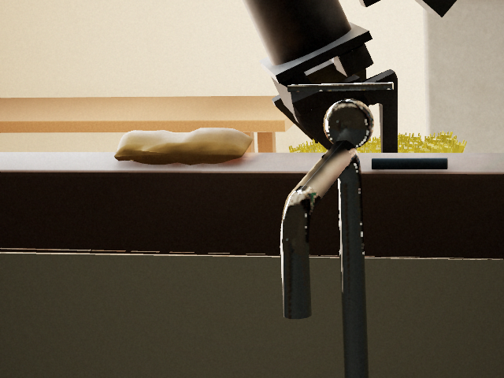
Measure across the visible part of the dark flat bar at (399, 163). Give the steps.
Real span ~ 4.4 cm
Opposite edges: (371, 163), (448, 163)
Apparent span = 448 - 371 = 77 px
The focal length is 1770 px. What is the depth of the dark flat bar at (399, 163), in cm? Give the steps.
Depth = focal length * real span / apparent span = 1770 * 4.4 / 77 = 101.1 cm
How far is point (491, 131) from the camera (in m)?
1.92
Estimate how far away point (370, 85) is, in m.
0.96
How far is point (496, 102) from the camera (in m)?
1.91
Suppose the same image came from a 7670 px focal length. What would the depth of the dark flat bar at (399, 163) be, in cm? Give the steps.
Depth = focal length * real span / apparent span = 7670 * 4.4 / 77 = 438.3 cm
